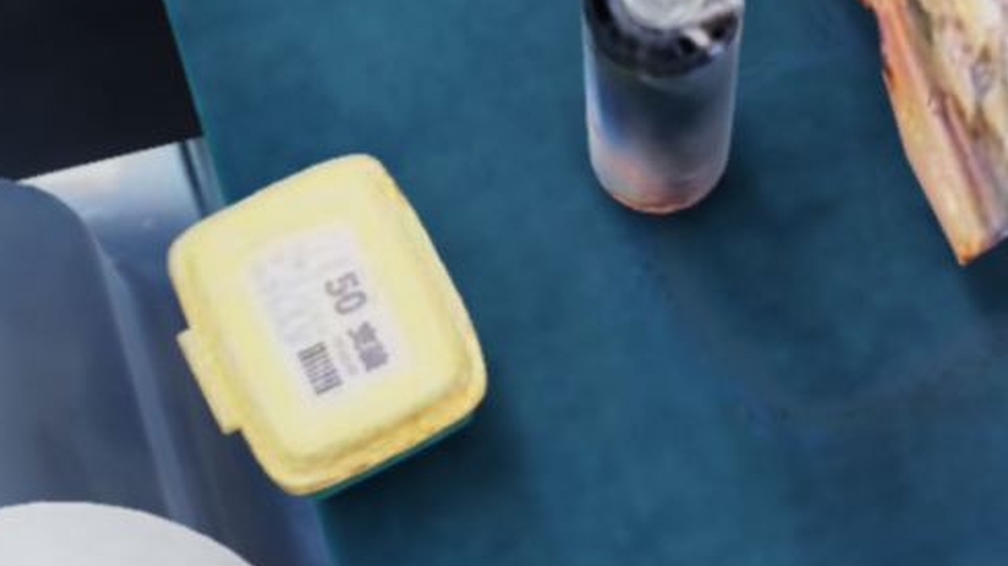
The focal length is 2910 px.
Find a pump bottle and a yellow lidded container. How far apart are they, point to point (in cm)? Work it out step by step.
Pump bottle: pixel (634, 118), depth ~ 85.9 cm
Yellow lidded container: pixel (369, 344), depth ~ 86.9 cm
Gap across the image ~ 10.4 cm
Depth gap = 86.9 - 85.9 = 1.0 cm
Total distance = sqrt(gap across the image**2 + depth gap**2) = sqrt(10.4**2 + 1.0**2) = 10.4 cm
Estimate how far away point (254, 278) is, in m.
0.876
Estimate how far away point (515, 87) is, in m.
0.959
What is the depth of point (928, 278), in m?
0.934
